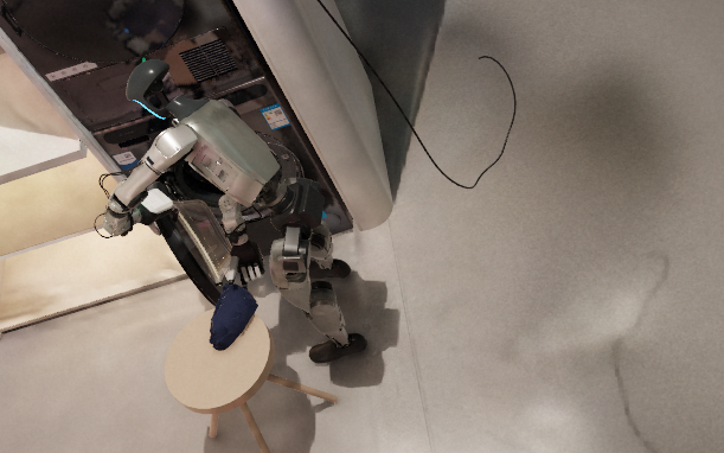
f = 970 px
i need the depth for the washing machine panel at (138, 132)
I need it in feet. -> 10.1 feet.
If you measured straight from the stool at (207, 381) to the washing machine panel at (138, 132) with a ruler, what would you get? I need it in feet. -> 2.7 feet.
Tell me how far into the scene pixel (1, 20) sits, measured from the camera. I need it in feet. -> 8.8 feet.
